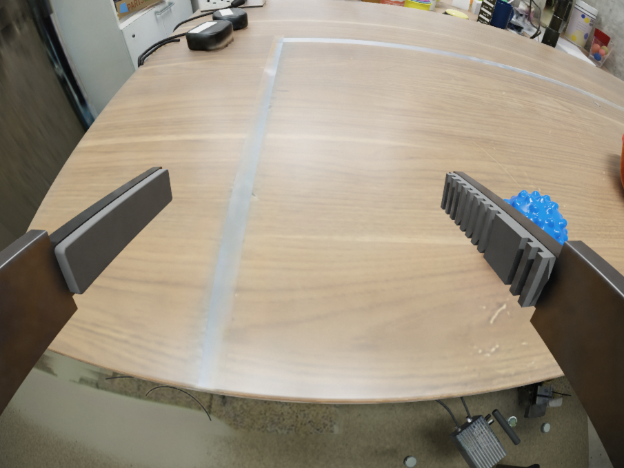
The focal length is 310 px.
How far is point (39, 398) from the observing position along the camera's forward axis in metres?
0.786

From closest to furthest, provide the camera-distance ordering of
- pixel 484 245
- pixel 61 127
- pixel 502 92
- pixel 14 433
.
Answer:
pixel 484 245 < pixel 502 92 < pixel 14 433 < pixel 61 127

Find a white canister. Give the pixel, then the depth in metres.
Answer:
[580,19], 0.739 metres

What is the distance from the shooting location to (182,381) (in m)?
0.161

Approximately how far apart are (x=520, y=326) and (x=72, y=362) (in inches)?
54.01

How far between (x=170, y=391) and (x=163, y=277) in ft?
3.085

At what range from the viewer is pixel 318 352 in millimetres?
175

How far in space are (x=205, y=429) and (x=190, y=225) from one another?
924 mm

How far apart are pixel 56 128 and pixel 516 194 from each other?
6.215ft

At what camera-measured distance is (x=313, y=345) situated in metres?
0.178

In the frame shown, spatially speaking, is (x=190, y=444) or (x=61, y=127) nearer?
(x=190, y=444)

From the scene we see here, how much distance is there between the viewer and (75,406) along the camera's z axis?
2.641 ft

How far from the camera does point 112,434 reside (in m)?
0.776

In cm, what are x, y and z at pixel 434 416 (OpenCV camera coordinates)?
(41.5, 61.5, 87.2)

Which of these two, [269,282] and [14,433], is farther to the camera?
[14,433]

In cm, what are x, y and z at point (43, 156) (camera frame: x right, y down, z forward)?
(-136.5, -38.6, 113.6)

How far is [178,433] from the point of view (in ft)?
2.675

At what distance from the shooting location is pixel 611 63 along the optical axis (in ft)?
2.342
